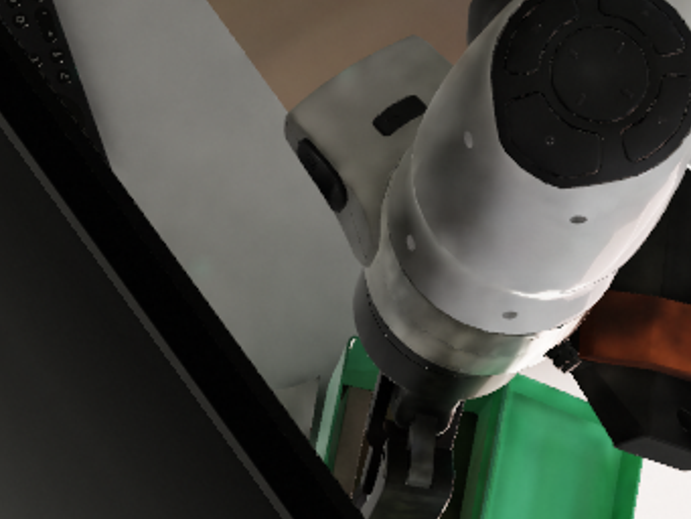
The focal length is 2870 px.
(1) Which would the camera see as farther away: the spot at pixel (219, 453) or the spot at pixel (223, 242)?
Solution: The spot at pixel (223, 242)
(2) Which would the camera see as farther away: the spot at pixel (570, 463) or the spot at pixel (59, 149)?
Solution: The spot at pixel (570, 463)
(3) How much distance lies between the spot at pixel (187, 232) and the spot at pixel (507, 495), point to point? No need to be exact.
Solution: 0.2 metres
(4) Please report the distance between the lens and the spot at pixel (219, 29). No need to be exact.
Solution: 1.4 metres
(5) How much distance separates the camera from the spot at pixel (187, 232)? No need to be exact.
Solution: 1.4 metres
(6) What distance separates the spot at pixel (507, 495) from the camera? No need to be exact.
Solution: 1.3 metres
